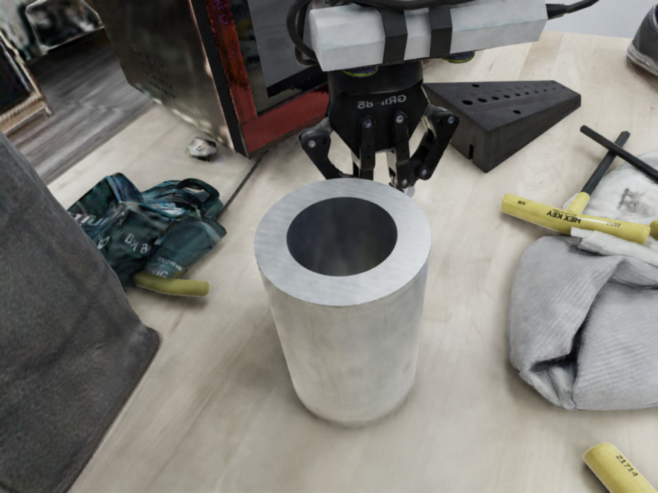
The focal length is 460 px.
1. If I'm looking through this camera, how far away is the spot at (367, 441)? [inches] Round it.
13 in
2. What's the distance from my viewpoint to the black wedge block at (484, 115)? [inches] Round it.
21 in
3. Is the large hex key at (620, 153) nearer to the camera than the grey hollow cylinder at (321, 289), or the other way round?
the grey hollow cylinder
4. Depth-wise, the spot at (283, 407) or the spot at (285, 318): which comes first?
the spot at (285, 318)
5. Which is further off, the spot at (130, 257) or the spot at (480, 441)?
the spot at (130, 257)
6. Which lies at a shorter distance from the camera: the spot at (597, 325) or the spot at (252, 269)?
the spot at (597, 325)
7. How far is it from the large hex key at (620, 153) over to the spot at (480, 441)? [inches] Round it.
14 in
